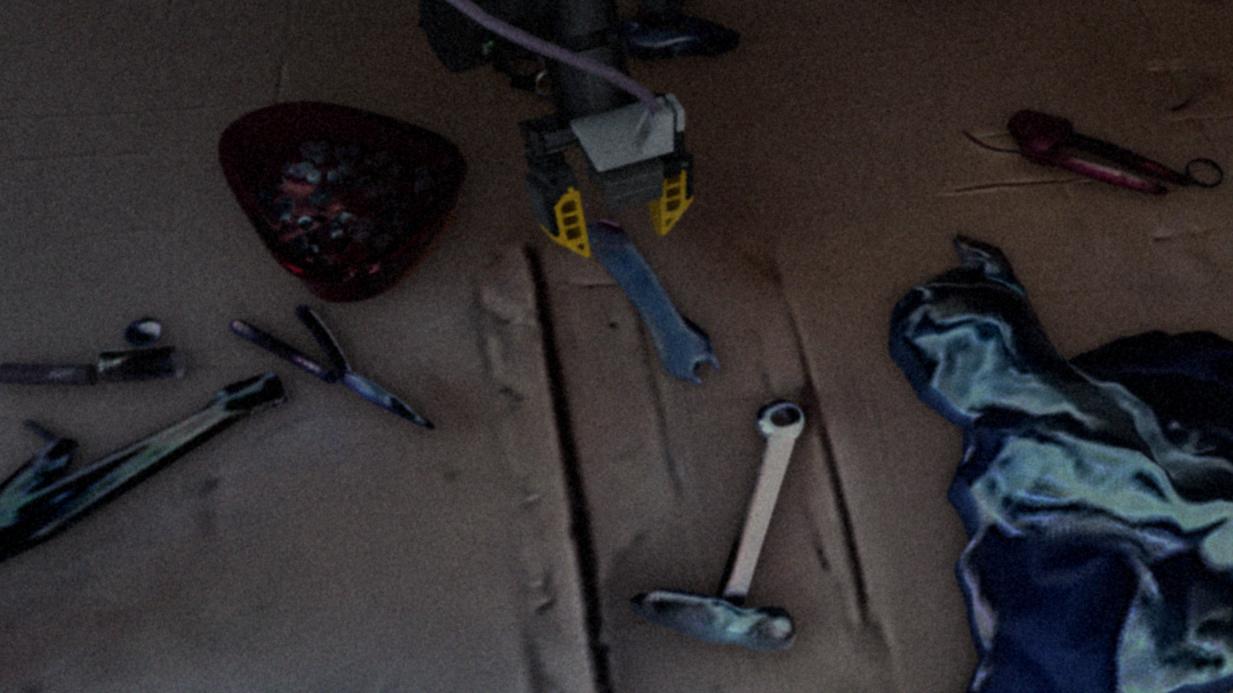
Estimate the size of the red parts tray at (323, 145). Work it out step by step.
Real span ≈ 17.7 cm
Edges: (223, 175), (448, 231)
Span in the image = √((448 − 223)² + (231 − 175)²) = 232 px
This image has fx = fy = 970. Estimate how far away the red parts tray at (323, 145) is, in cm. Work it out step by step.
Distance = focal length × real span ÷ span in the image = 970 × 17.7 ÷ 232 = 74.0 cm
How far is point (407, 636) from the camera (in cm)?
63.1
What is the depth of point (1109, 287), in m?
0.79
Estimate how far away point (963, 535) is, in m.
0.68
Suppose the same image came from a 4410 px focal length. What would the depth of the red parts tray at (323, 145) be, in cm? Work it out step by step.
Distance = focal length × real span ÷ span in the image = 4410 × 17.7 ÷ 232 = 336.5 cm
